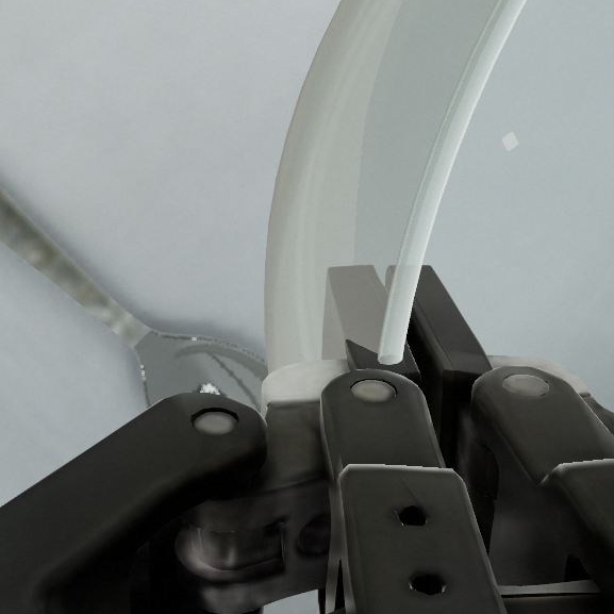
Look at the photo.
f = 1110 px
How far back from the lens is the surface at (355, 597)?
87mm.
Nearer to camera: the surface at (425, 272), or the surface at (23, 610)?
The surface at (23, 610).
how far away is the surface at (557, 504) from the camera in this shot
105mm.
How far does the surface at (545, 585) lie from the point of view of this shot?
99mm.
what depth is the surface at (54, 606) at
94mm.
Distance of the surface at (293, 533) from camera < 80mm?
No.
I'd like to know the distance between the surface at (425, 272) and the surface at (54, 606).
85mm.
